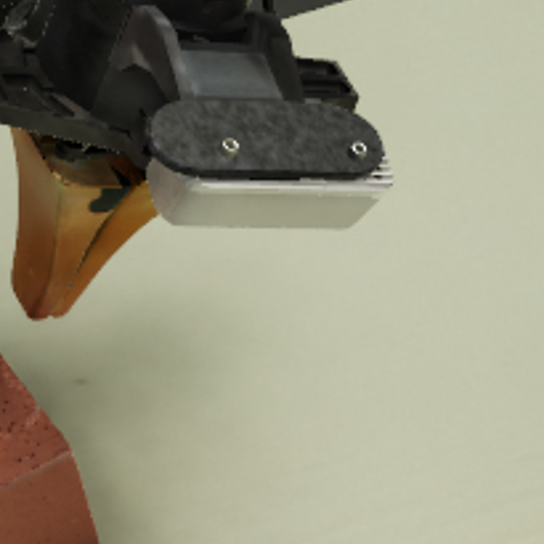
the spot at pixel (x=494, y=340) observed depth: 182 cm.
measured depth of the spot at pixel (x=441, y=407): 180 cm.
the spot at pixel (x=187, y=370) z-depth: 184 cm.
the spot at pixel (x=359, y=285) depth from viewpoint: 185 cm.
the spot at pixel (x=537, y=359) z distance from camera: 181 cm.
